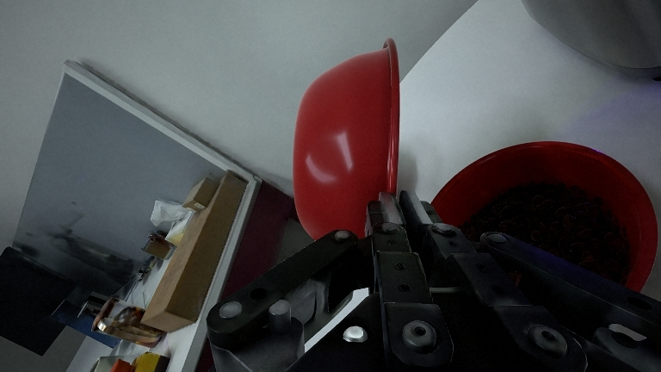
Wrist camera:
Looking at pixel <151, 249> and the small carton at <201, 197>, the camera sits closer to the small carton at <201, 197>.
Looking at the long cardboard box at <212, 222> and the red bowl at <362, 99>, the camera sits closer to the red bowl.
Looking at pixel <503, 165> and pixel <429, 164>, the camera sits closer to pixel <503, 165>.
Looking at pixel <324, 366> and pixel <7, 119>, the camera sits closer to pixel <324, 366>.
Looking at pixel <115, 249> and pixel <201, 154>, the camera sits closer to pixel <201, 154>.
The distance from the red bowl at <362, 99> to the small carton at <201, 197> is 0.92 metres.
